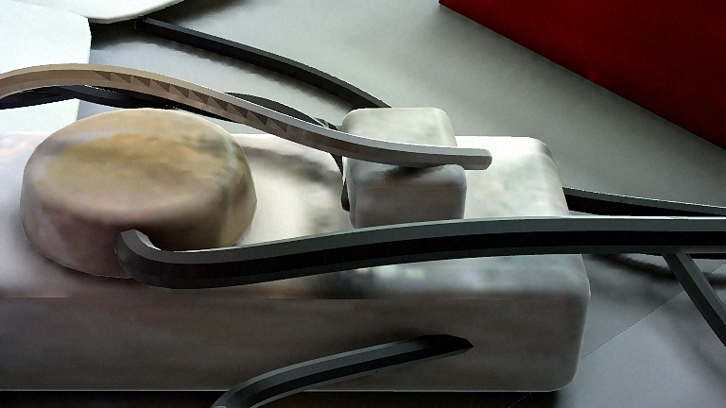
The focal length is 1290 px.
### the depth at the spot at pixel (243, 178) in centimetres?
23.8

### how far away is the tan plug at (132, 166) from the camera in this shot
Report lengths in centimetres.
23.5

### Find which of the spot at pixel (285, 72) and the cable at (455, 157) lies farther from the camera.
spot at pixel (285, 72)

